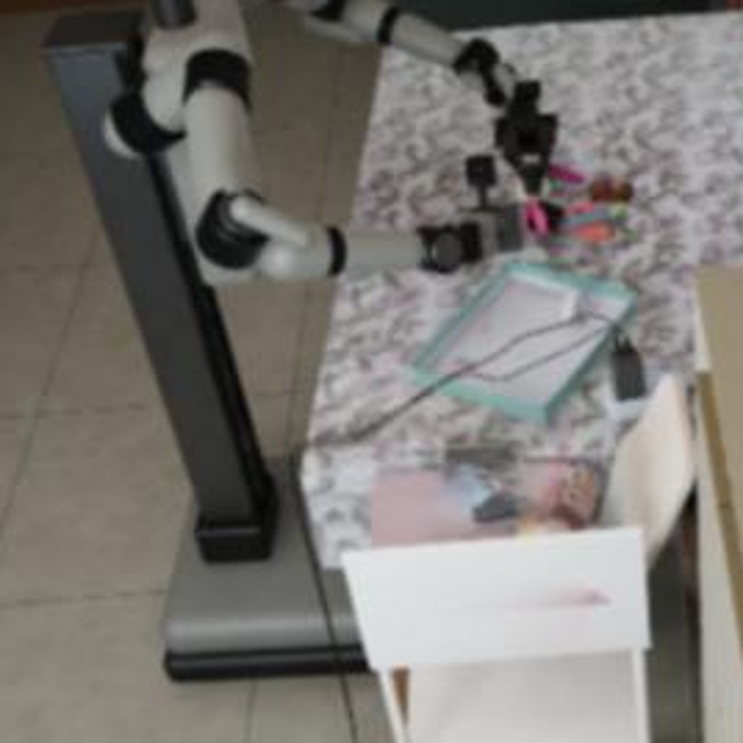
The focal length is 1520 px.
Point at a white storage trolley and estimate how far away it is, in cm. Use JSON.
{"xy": [481, 658], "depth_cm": 202.4}
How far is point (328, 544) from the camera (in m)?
2.27
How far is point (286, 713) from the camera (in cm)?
281.0
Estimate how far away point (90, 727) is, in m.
2.83
